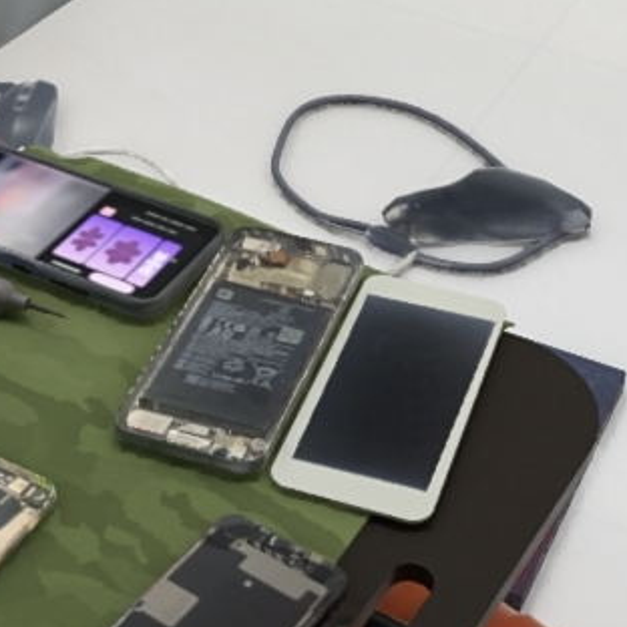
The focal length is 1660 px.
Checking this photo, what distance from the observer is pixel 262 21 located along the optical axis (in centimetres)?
169.2

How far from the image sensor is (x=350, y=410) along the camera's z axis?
0.770 m

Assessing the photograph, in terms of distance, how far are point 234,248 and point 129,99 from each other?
28.79 inches

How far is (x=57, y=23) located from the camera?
1.672 metres

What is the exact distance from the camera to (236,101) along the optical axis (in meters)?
1.569

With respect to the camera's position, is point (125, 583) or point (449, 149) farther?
point (449, 149)

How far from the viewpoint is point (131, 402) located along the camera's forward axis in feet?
2.523

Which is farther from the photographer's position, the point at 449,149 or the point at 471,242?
the point at 449,149

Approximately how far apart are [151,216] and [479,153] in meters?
0.687

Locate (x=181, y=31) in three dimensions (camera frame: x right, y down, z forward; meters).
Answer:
(-0.134, -0.286, 1.669)

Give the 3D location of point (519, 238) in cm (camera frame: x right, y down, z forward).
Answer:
(17.4, -6.4, 140.6)

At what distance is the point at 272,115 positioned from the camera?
5.094ft

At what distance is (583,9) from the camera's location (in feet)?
5.707

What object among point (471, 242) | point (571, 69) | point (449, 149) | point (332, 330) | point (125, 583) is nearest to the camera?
point (125, 583)

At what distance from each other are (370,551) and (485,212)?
71.5cm

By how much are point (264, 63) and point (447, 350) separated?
870 millimetres

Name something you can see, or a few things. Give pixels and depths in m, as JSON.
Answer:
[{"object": "charging phone", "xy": [155, 260], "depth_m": 0.838}, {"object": "white phone", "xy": [404, 330], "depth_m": 0.816}, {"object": "open dark phone", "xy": [276, 318], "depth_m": 0.810}]

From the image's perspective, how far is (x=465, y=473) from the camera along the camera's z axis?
29.59 inches
